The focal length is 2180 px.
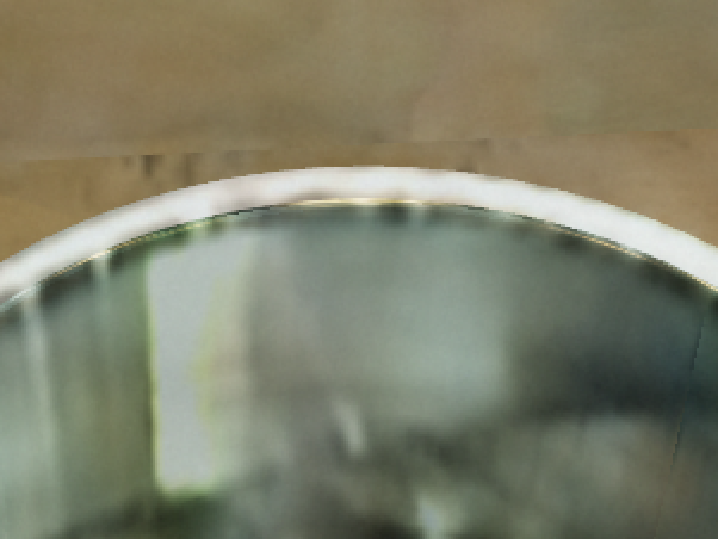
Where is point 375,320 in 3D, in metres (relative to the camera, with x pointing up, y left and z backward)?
(-0.009, -0.003, -0.372)

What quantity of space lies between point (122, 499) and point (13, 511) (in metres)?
0.027

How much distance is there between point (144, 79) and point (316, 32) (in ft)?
0.135

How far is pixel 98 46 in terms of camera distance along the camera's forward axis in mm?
492

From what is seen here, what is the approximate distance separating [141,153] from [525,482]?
0.524ft

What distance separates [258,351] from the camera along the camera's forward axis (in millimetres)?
374

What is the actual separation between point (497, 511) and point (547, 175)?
131mm

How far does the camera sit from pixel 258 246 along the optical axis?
0.356 m

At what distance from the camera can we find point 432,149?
0.520 metres

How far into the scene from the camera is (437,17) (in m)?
0.496

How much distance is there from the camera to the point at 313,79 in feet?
1.657

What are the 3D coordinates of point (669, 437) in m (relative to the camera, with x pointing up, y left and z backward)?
(-0.028, -0.052, -0.368)

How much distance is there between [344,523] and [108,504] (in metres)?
0.050

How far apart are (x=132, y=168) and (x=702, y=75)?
13.6 cm

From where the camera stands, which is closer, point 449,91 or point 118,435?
point 118,435

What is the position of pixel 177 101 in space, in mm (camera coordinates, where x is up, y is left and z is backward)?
(39, 42, -505)

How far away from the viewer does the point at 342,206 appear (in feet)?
1.159

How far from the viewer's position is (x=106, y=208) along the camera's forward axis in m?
0.502

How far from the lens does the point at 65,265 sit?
0.340 meters
